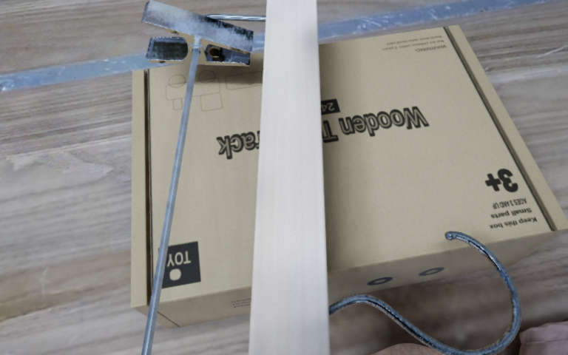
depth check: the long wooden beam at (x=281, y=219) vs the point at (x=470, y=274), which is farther the point at (x=470, y=274)
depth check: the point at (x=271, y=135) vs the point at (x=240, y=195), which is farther the point at (x=240, y=195)
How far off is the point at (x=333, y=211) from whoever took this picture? 20.2 cm
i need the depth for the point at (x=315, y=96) 18.8 cm
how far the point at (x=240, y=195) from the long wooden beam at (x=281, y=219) 5.4 cm
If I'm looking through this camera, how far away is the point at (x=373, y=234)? 19.6 cm
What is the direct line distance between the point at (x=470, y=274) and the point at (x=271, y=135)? 15.9 cm
